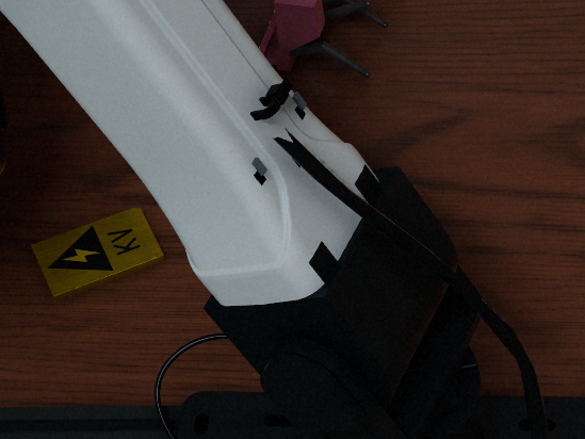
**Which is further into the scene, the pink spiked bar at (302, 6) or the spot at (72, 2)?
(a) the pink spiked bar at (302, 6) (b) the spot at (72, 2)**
(a)

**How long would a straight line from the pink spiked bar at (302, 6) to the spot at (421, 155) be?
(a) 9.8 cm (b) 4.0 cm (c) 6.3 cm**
(a)

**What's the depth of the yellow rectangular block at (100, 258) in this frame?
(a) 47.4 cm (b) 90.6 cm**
(b)

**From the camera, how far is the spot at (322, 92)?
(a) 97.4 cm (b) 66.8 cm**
(a)

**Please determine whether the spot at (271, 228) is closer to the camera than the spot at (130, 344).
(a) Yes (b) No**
(a)

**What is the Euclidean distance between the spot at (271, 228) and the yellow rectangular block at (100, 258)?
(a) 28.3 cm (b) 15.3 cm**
(a)

